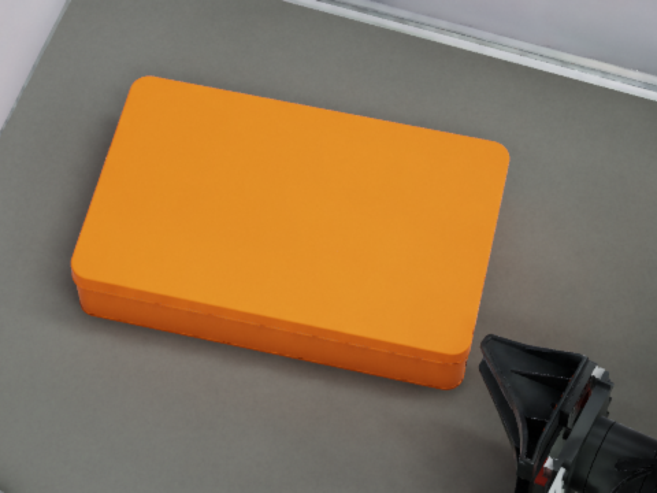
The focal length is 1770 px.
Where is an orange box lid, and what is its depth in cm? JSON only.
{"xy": [226, 201], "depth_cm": 142.9}
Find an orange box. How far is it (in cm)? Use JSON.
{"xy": [181, 323], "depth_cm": 142.6}
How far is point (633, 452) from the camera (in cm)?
122.7
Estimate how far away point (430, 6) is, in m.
1.659
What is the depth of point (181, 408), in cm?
140.9
